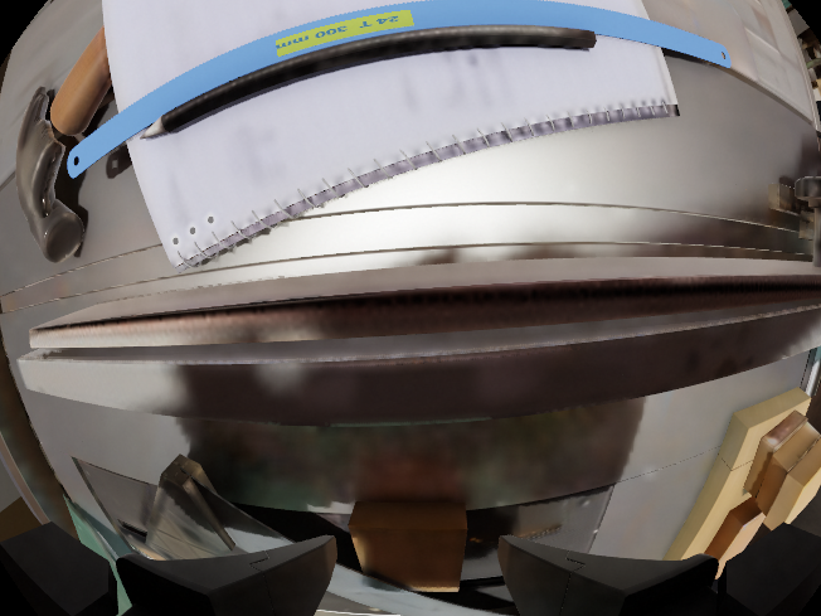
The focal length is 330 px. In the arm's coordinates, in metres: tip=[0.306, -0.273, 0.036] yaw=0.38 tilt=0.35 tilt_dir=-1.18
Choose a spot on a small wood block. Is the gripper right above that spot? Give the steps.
Small wood block: pixel (418, 561)
Spot straight below the gripper: (417, 495)
Error right in the picture ~ 0.001 m
Error up in the picture ~ -0.028 m
Picture right, in the arm's axes = (cos(yaw), sin(yaw)) = (cos(0.38), sin(0.38)) = (0.929, 0.371)
Picture up, in the arm's axes = (-sin(yaw), cos(yaw)) = (-0.371, 0.929)
Move = error right * picture right + error up * picture up = 0.001 * (0.929, 0.371) + (-0.028) * (-0.371, 0.929) = (0.011, -0.026) m
Goal = tip + move = (0.306, -0.273) + (0.011, -0.026) = (0.317, -0.299) m
Length of the move = sqrt(0.011**2 + (-0.026)**2) = 0.028 m
Lined up (within 0.02 m)? 0.028 >= 0.02, so no
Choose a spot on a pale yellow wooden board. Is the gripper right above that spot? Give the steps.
Pale yellow wooden board: pixel (724, 493)
Spot straight below the gripper: (417, 495)
Error right in the picture ~ 0.190 m
Error up in the picture ~ -0.029 m
Picture right, in the arm's axes = (cos(yaw), sin(yaw)) = (cos(0.38), sin(0.38)) = (0.929, 0.371)
Picture up, in the arm's axes = (-sin(yaw), cos(yaw)) = (-0.371, 0.929)
Move = error right * picture right + error up * picture up = 0.190 * (0.929, 0.371) + (-0.029) * (-0.371, 0.929) = (0.187, 0.044) m
Goal = tip + move = (0.306, -0.273) + (0.187, 0.044) = (0.493, -0.229) m
Length of the move = sqrt(0.187**2 + 0.044**2) = 0.192 m
Lined up (within 0.02 m)? 0.192 >= 0.02, so no
